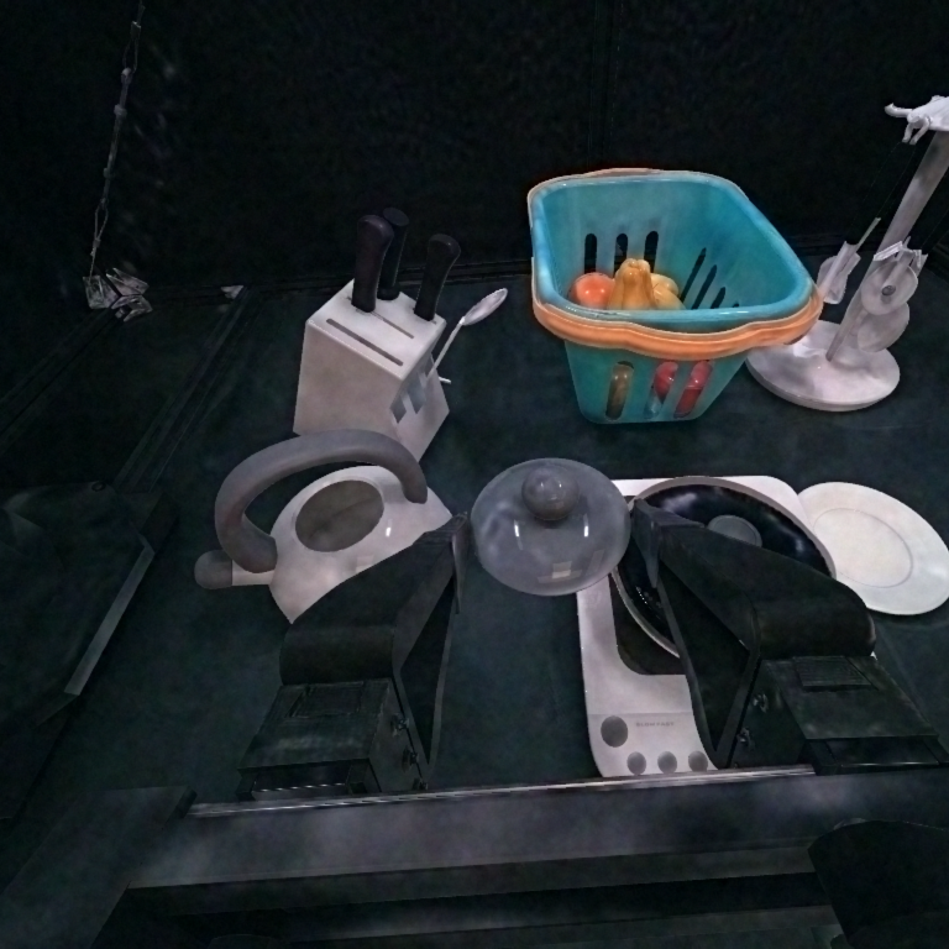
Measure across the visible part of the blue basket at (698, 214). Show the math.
Actual size ≈ 18.1 cm
Opposite edges: (532, 299), (816, 286)
Size in pixels = √((816 − 532)² + (299 − 286)²) = 284 px
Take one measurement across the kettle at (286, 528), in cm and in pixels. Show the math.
Actual size ≈ 13.0 cm
Opposite edges: (200, 585), (408, 450)
Size in pixels = √((408 − 200)² + (585 − 450)²) = 248 px
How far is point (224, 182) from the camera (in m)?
0.45
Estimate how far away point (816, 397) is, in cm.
36.9
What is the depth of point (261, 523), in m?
0.32
